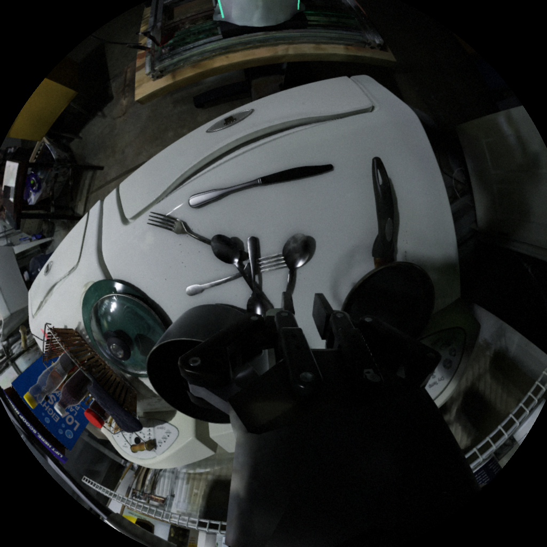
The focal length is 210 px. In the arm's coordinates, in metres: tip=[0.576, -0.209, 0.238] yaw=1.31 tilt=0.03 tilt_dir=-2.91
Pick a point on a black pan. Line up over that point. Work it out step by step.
Black pan: pixel (404, 310)
Spot straight below the gripper: (287, 260)
Gap right in the image ~ 0.242 m
Gap up in the image ~ -0.084 m
Image right, in the arm's axes = (cos(yaw), sin(yaw)) = (cos(1.31), sin(1.31)) = (0.258, 0.966)
Image up, in the arm's axes = (-sin(yaw), cos(yaw)) = (-0.966, 0.258)
Move = gap right * image right + gap up * image up = 0.242 * (0.258, 0.966) + (-0.084) * (-0.966, 0.258) = (0.144, 0.212) m
Goal = tip + move = (0.576, -0.209) + (0.144, 0.212) = (0.720, 0.003) m
Distance to move = sqrt(0.144**2 + 0.212**2) = 0.256 m
Lined up already (within 0.02 m)? 0.256 >= 0.02, so no
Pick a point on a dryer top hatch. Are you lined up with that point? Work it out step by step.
Dryer top hatch: pixel (289, 110)
Spot straight below the gripper: (287, 260)
Gap right in the image ~ -0.009 m
Gap up in the image ~ 0.266 m
Image right, in the arm's axes = (cos(yaw), sin(yaw)) = (cos(1.31), sin(1.31)) = (0.258, 0.966)
Image up, in the arm's axes = (-sin(yaw), cos(yaw)) = (-0.966, 0.258)
Move = gap right * image right + gap up * image up = -0.009 * (0.258, 0.966) + 0.266 * (-0.966, 0.258) = (-0.259, 0.060) m
Goal = tip + move = (0.576, -0.209) + (-0.259, 0.060) = (0.317, -0.149) m
Distance to move = sqrt((-0.259)**2 + 0.060**2) = 0.266 m
Lined up (within 0.02 m)? 0.266 >= 0.02, so no
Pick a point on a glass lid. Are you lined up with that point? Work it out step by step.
Glass lid: pixel (127, 349)
Spot straight below the gripper: (287, 260)
Gap right in the image ~ -0.272 m
Gap up in the image ~ -0.154 m
Image right, in the arm's axes = (cos(yaw), sin(yaw)) = (cos(1.31), sin(1.31)) = (0.258, 0.966)
Image up, in the arm's axes = (-sin(yaw), cos(yaw)) = (-0.966, 0.258)
Move = gap right * image right + gap up * image up = -0.272 * (0.258, 0.966) + (-0.154) * (-0.966, 0.258) = (0.079, -0.302) m
Goal = tip + move = (0.576, -0.209) + (0.079, -0.302) = (0.655, -0.511) m
Distance to move = sqrt(0.079**2 + (-0.302)**2) = 0.312 m
Lined up (within 0.02 m)? 0.312 >= 0.02, so no
